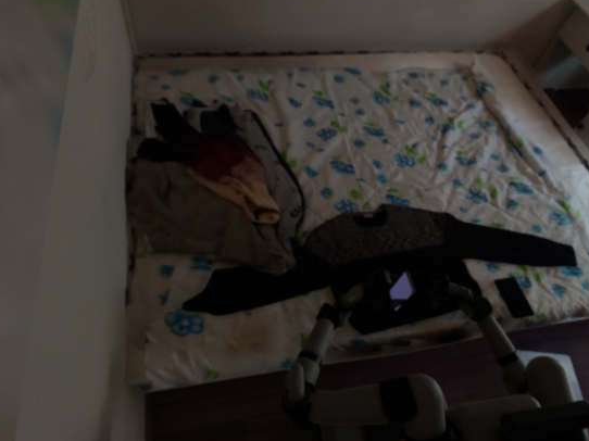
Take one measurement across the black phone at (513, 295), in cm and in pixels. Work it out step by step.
True size ≈ 14.8 cm
Edge pixels: (504, 278), (524, 316)
Apparent size = √((524 − 504)² + (316 − 278)²) = 43 px
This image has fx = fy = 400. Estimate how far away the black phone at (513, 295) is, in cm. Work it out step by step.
Distance = focal length × true size / apparent size = 400 × 14.8 / 43 = 137.7 cm
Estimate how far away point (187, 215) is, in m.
1.404
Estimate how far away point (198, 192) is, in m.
1.446
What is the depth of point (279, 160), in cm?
166.3
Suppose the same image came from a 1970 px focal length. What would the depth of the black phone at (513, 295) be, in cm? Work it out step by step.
Distance = focal length × true size / apparent size = 1970 × 14.8 / 43 = 678.0 cm
